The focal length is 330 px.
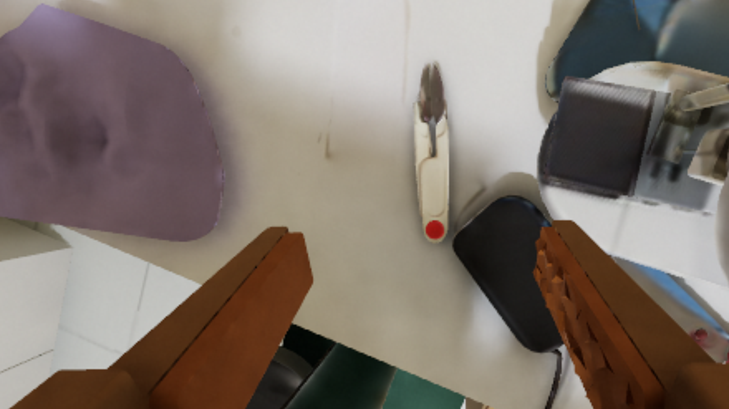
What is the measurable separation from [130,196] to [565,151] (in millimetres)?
290

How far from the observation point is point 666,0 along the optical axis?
0.509 feet

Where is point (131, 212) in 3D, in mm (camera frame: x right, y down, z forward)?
(-156, 6, 280)

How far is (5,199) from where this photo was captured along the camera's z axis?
1.035 feet

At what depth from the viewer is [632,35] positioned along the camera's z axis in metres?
0.163

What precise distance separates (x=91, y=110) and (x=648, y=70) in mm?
344

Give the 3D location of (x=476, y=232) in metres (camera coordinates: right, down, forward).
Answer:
(0.074, 0.018, 0.193)

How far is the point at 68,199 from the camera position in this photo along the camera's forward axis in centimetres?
29.5

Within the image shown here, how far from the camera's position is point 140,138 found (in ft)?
0.875

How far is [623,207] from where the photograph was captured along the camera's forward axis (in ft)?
0.380

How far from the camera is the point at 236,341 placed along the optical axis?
1.86 inches

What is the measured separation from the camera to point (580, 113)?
0.117 m

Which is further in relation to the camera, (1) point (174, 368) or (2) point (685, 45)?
(2) point (685, 45)

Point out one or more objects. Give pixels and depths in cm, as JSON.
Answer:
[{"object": "white thread snips", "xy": [429, 196], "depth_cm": 20.9}]

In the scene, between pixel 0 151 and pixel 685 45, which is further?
pixel 0 151

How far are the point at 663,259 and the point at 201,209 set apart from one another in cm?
27.3

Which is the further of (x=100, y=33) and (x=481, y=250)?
(x=100, y=33)

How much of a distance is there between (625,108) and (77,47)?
343mm
